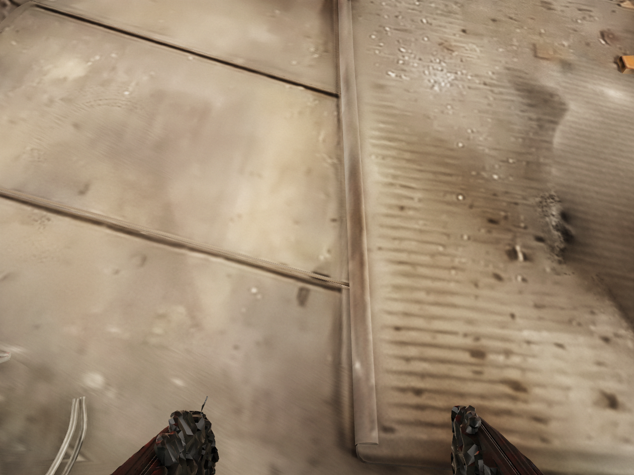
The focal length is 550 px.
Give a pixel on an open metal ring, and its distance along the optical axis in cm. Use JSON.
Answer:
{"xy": [69, 468], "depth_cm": 18.4}

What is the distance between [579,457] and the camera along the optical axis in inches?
8.97

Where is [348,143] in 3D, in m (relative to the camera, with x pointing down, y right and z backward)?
(-0.052, 0.018, -0.304)

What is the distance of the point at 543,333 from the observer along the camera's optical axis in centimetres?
26.0

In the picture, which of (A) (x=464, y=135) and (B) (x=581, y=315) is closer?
(B) (x=581, y=315)

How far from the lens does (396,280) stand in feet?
0.853

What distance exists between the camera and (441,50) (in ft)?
1.239

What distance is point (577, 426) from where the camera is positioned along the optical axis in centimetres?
23.6

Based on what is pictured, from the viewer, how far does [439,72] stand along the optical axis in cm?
36.2

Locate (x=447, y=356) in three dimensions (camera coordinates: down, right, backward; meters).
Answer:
(0.053, 0.058, -0.243)

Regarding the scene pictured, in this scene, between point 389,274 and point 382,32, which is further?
point 382,32

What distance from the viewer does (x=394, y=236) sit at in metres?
0.275

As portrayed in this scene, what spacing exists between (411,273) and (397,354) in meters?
0.044

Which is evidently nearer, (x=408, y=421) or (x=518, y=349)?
(x=408, y=421)

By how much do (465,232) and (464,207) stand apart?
1.7 cm

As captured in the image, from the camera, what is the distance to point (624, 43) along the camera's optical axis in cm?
43.4

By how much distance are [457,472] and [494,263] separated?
202 mm

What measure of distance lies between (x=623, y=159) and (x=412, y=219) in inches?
6.51
